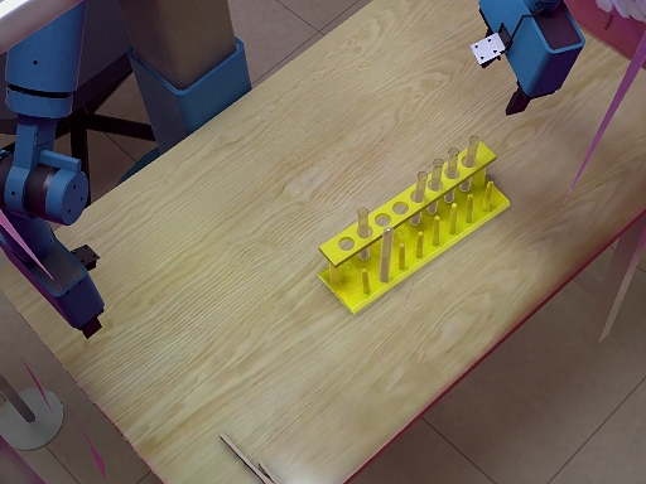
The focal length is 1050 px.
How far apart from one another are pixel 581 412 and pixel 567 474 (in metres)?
0.139

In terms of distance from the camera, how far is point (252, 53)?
2737 millimetres

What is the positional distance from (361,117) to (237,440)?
568 mm

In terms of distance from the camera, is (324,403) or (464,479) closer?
(324,403)

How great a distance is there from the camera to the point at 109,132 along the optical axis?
251.0cm

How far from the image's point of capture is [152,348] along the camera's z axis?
150.4cm

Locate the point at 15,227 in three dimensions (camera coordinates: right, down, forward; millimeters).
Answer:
(-320, -15, 1093)

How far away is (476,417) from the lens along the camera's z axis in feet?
7.212

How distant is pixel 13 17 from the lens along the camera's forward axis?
436 millimetres

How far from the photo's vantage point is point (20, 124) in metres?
1.005

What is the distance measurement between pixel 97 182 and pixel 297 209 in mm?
1083

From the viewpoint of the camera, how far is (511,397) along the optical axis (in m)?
2.216

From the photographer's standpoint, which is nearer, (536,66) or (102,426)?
(536,66)

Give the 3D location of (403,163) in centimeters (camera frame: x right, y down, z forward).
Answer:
(12.5, -12.3, 164.1)

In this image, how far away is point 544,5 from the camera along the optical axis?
3.639 feet

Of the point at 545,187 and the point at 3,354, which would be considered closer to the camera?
the point at 545,187

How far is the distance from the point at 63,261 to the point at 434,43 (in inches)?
33.10
